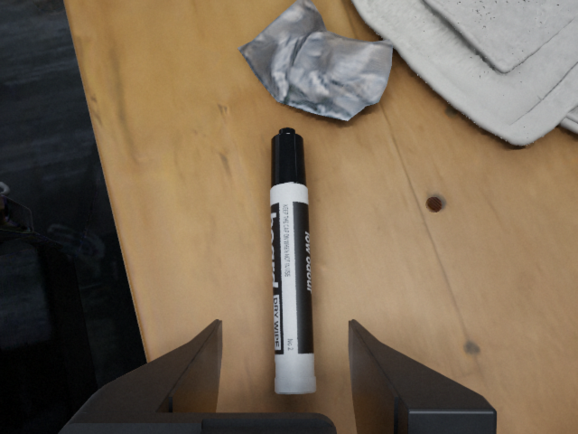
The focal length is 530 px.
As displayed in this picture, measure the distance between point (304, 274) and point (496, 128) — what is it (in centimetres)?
11.9

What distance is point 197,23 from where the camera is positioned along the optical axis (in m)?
0.284

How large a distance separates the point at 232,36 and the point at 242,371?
171 mm

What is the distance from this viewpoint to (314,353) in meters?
0.242

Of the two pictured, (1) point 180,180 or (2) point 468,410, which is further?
(1) point 180,180

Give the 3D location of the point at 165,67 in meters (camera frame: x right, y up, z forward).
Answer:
(-0.064, 0.078, 0.278)

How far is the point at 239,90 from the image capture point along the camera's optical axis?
0.274m

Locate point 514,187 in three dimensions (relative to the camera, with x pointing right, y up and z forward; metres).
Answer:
(0.111, 0.014, 0.262)

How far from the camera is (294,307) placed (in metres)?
0.229

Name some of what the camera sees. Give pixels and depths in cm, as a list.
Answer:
- crumpled foil (338, 64): 25.9 cm

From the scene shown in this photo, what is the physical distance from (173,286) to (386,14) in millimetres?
176

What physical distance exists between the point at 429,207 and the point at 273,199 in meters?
0.077

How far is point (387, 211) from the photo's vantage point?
0.259 m

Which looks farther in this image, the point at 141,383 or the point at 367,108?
the point at 367,108

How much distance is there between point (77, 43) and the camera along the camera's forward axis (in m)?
0.281

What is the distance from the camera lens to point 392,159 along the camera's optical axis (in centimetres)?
26.5

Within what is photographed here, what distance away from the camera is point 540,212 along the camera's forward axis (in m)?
0.259

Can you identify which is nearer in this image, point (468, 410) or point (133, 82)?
point (468, 410)
